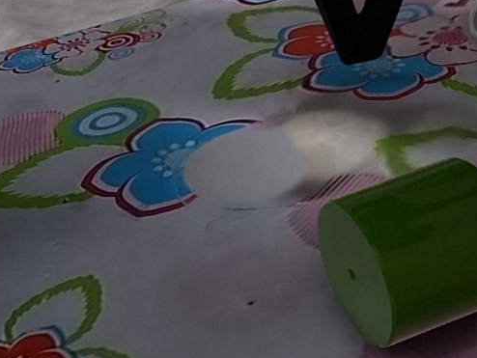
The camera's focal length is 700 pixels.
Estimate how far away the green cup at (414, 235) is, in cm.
22.0
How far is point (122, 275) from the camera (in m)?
0.287
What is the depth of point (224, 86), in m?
0.412
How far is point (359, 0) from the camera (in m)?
0.487
